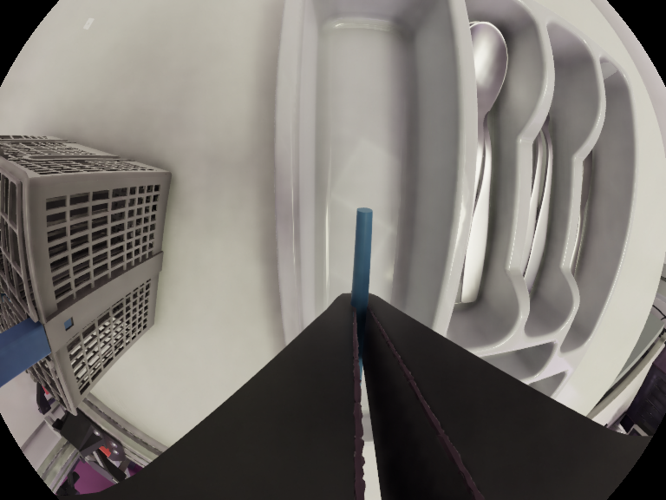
Of the spot at pixel 261,274 and the grey cutlery basket at 63,291, the lower depth value goes to the grey cutlery basket at 63,291.
Between the silver utensil at 473,254 and the spot at pixel 137,143, the distance is 27.0 cm.
The distance from the camera to the silver utensil at 473,254 exceeds that to the spot at pixel 288,184 by 5.9 cm.
Seen from the camera, the spot at pixel 137,143 lies at a depth of 14.8 cm.
Of the pair the spot at pixel 571,230 and the spot at pixel 455,55, the one farther out is the spot at pixel 571,230.
